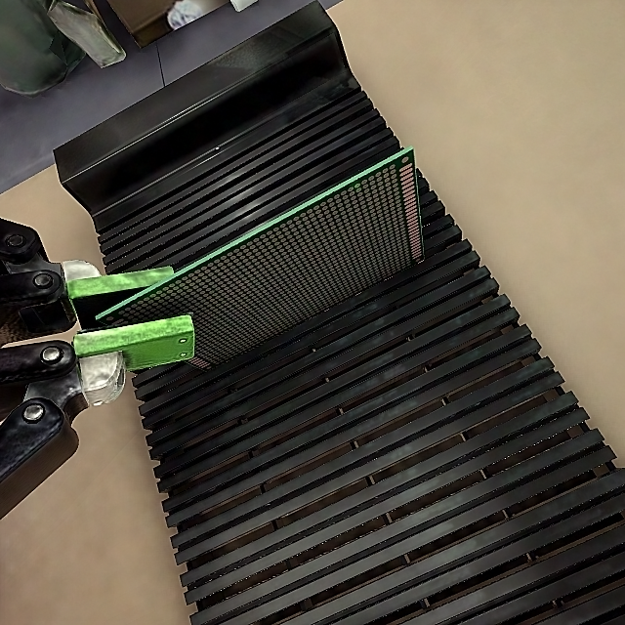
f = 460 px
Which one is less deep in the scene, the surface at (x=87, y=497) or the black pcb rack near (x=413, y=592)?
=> The black pcb rack near (x=413, y=592)
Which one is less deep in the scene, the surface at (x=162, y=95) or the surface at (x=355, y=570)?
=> The surface at (x=355, y=570)
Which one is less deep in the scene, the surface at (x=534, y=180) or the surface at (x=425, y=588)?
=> The surface at (x=425, y=588)
